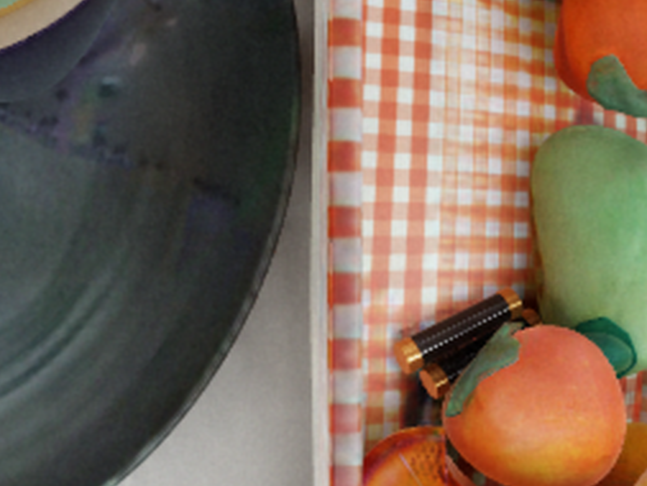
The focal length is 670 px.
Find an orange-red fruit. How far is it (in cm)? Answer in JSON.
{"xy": [540, 384], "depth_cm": 17.1}
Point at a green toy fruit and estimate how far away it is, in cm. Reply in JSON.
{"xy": [615, 280], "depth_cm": 18.5}
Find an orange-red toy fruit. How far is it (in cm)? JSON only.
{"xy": [630, 26], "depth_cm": 16.7}
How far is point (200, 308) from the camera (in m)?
0.18
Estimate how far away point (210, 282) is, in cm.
17.7
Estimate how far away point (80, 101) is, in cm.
17.8
